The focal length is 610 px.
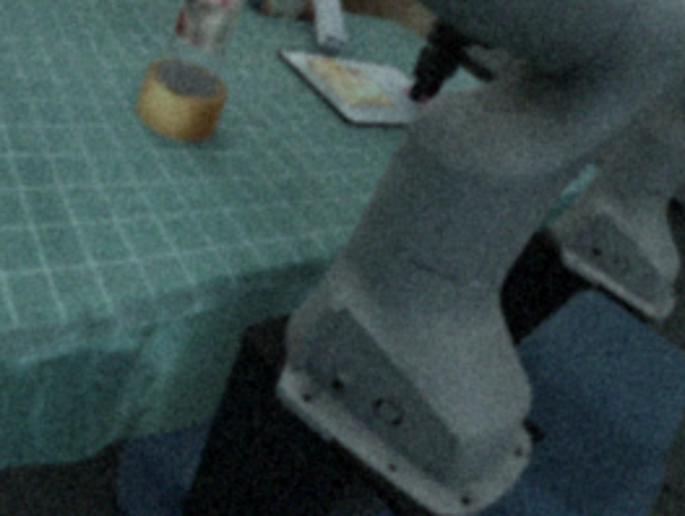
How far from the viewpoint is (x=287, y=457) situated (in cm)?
49.5

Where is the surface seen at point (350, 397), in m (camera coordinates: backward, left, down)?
(-0.437, -0.003, 0.100)

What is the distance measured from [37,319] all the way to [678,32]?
457 millimetres

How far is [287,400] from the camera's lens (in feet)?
1.438

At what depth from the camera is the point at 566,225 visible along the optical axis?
82.2 cm

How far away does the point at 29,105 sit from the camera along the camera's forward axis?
0.575 m

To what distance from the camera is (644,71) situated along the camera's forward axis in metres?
0.310

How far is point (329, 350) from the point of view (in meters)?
0.434

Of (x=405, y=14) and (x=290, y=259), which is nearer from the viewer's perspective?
(x=290, y=259)

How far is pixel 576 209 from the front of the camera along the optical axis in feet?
2.672

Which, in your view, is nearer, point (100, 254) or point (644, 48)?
point (644, 48)

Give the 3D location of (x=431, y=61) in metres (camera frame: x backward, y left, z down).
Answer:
(-0.947, -0.139, -0.316)

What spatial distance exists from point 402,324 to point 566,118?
16.9 centimetres

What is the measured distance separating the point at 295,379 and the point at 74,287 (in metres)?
0.177

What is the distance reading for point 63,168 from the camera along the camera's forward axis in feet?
1.747

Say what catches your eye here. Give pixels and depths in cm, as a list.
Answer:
- beige food bag [339,76]: 92.7 cm
- clear plastic bottle [191,74]: 62.3 cm

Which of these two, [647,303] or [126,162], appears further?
[647,303]

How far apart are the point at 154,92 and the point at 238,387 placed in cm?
31.6
